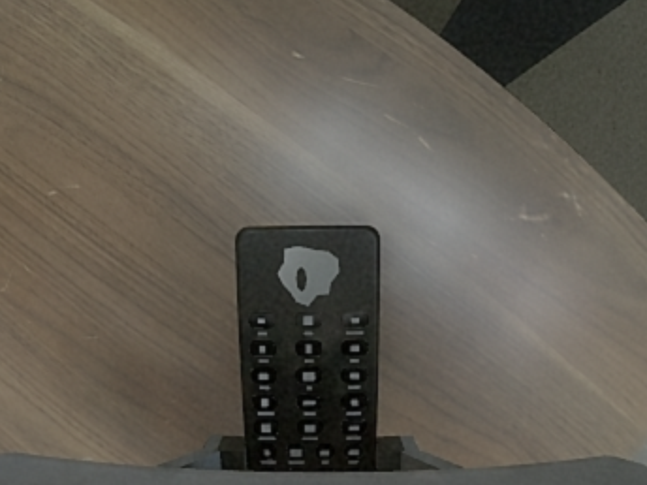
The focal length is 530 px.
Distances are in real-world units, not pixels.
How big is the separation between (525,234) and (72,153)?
291mm

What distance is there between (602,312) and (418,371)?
0.429ft

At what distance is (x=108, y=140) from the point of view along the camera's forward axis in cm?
31.4

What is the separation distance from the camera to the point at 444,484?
0.406 ft

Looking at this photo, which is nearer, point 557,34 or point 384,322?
point 384,322

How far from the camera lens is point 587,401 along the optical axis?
32.0 cm

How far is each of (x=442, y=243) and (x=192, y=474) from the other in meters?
0.224

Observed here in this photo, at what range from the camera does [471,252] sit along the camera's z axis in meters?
0.316

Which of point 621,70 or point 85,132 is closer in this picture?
point 85,132

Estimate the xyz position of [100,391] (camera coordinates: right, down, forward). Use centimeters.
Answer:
(-14.7, 9.6, 32.0)

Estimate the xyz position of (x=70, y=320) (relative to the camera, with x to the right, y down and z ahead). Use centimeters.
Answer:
(-16.5, 4.8, 31.8)

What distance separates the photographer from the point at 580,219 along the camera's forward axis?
0.315 meters

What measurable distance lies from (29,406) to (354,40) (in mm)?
326

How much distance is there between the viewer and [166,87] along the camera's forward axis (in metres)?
0.312

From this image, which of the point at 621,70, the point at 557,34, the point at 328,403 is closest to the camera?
the point at 328,403

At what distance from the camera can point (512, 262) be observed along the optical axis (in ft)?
1.037

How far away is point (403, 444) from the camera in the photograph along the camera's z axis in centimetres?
17.2
